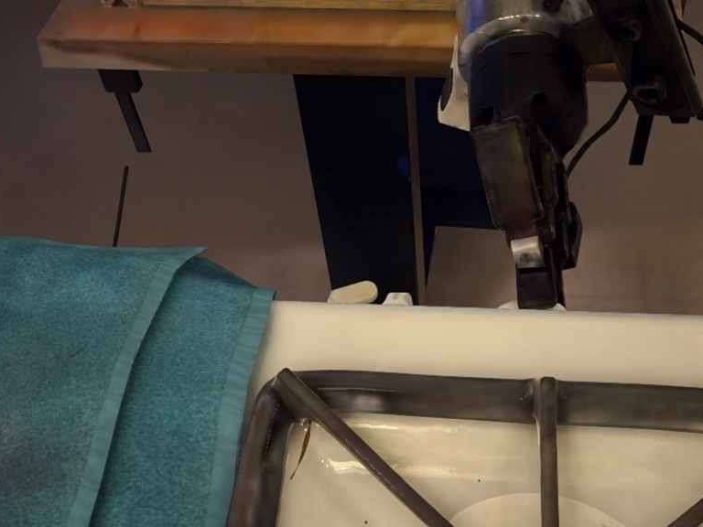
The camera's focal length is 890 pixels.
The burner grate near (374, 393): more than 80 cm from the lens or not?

No.

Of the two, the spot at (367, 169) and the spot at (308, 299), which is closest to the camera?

The spot at (367, 169).

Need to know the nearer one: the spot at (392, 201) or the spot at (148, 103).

The spot at (392, 201).

